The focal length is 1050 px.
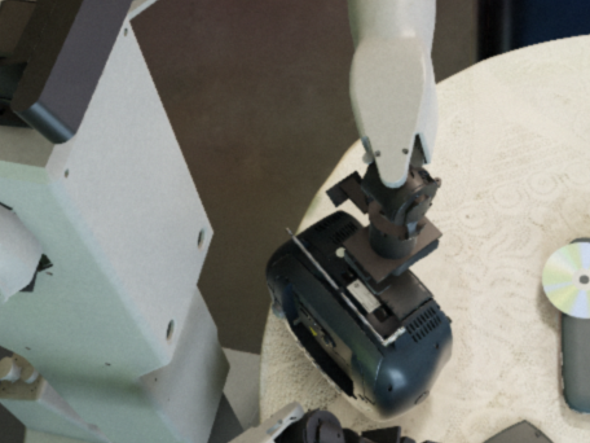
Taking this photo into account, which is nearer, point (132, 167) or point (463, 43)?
point (132, 167)

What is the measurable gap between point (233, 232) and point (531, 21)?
3.142 feet

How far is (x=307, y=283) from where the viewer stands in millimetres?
1356

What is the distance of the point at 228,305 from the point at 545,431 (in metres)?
1.185

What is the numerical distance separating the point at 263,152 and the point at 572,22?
965mm

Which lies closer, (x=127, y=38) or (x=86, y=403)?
(x=127, y=38)

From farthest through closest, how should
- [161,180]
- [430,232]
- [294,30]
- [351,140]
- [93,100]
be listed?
[294,30], [351,140], [430,232], [161,180], [93,100]

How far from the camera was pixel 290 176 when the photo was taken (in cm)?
264.6

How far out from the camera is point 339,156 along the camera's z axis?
2.659 meters

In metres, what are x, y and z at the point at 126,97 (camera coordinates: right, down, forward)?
(-0.155, -0.114, 0.973)

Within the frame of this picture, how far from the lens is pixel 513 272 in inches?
60.81

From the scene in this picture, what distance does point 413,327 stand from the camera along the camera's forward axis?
1315 millimetres

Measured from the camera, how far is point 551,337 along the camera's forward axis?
1490 millimetres

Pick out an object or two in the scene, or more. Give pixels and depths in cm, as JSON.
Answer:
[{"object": "black cd player", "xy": [305, 288], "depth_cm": 135.6}]

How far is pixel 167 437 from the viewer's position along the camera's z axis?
1.519 m

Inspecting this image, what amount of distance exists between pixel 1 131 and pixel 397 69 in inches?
17.54

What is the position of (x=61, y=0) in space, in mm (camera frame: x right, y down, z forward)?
(-183, -173, 834)

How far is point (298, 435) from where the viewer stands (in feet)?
4.019
